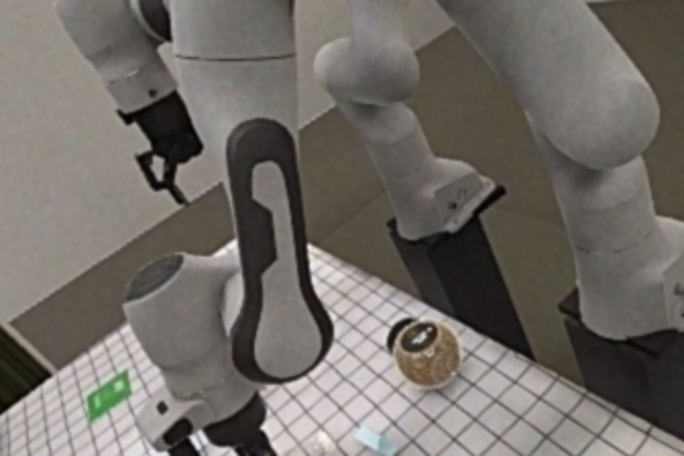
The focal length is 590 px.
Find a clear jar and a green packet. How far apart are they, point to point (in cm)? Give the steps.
Clear jar: pixel (438, 347), depth ≈ 82.9 cm
Green packet: pixel (112, 391), depth ≈ 116.4 cm
Gap in the image plane ≈ 64.9 cm
Depth gap = 116.4 - 82.9 = 33.5 cm
Total distance = √(gap in the image plane² + depth gap²) = √(64.9² + 33.5²) = 73.0 cm
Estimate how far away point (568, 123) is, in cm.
57.1
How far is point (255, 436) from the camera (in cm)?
68.9
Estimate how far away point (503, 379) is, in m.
0.829
